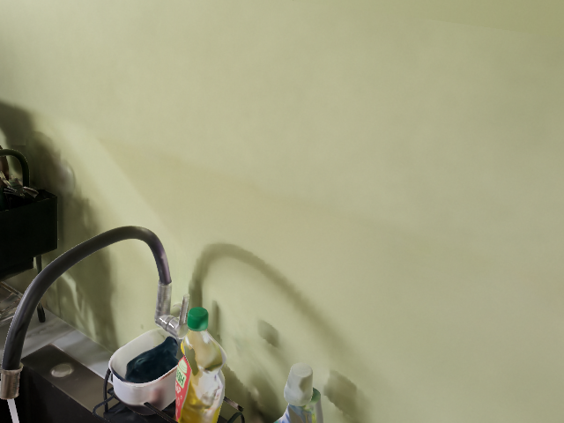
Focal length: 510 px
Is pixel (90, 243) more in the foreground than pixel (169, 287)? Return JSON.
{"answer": true}

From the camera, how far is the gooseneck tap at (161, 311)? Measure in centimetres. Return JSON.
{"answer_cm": 88}

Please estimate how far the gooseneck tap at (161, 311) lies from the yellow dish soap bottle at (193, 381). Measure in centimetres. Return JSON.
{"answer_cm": 14}

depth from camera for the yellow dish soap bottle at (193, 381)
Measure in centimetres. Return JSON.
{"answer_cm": 80}

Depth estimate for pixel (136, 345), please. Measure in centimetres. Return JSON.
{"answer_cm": 90}

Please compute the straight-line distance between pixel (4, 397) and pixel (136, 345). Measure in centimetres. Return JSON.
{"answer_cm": 30}

